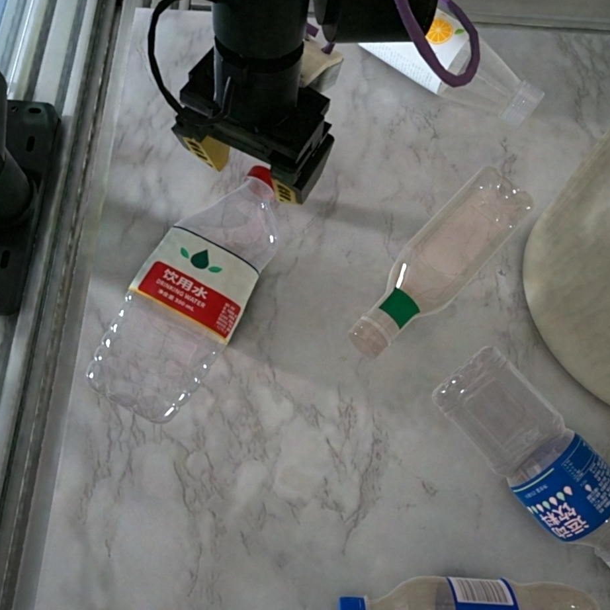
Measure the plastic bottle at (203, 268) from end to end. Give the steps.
Actual size ≈ 21.2 cm
Edges: (127, 410), (254, 174)
Size in pixels = √((254 − 127)² + (410 − 174)²) = 268 px
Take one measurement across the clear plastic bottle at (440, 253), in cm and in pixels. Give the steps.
Actual size ≈ 5.5 cm
Edges: (417, 232), (470, 280)
Size in pixels = √((470 − 417)² + (280 − 232)²) = 72 px
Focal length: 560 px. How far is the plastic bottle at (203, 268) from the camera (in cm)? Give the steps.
Depth = focal length × actual size / size in pixels = 560 × 21.2 / 268 = 44.3 cm
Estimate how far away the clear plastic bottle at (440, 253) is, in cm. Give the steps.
Depth = focal length × actual size / size in pixels = 560 × 5.5 / 72 = 42.8 cm
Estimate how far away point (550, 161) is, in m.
0.541
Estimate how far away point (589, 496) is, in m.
0.365
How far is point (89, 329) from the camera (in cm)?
45.0
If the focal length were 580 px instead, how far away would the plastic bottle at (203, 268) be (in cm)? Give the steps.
Depth = focal length × actual size / size in pixels = 580 × 21.2 / 268 = 45.9 cm
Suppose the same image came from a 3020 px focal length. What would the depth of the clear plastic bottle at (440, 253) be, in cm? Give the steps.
Depth = focal length × actual size / size in pixels = 3020 × 5.5 / 72 = 230.7 cm
